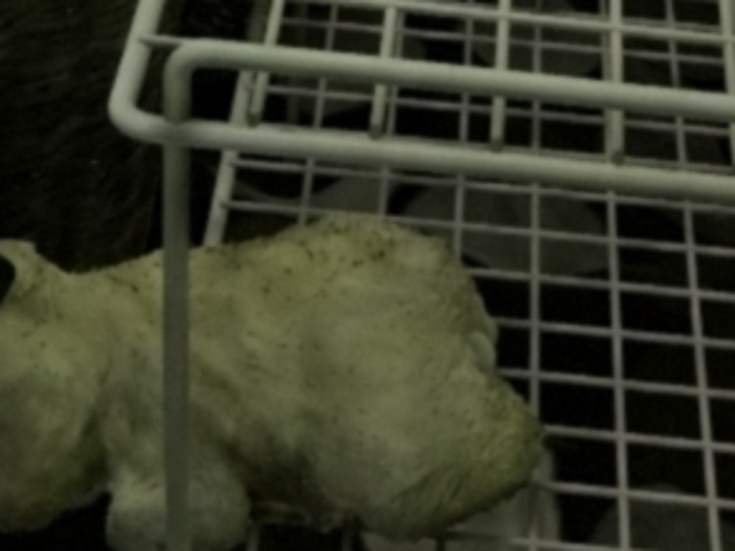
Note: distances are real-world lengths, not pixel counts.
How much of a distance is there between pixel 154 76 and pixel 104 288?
0.247 m

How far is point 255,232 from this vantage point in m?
1.063

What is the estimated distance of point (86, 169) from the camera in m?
0.909

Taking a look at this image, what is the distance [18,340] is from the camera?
66.1cm

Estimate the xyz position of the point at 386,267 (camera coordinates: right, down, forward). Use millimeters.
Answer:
(5, -2, 679)

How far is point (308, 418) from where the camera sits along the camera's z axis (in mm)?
677

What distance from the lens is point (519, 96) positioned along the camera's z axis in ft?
1.719

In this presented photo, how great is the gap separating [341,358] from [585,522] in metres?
0.283

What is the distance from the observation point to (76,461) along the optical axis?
2.226 feet

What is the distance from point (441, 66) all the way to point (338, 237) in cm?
17.0

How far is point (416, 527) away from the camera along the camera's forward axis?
2.249 ft

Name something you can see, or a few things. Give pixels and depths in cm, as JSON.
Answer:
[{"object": "wire shelf", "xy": [177, 267], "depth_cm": 55.4}, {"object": "cream plush animal", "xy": [358, 371], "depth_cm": 67.3}]

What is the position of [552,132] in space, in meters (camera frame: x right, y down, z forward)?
(0.096, -0.075, 1.259)

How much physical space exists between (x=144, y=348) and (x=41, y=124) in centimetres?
21.3

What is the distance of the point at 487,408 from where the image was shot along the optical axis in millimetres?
684
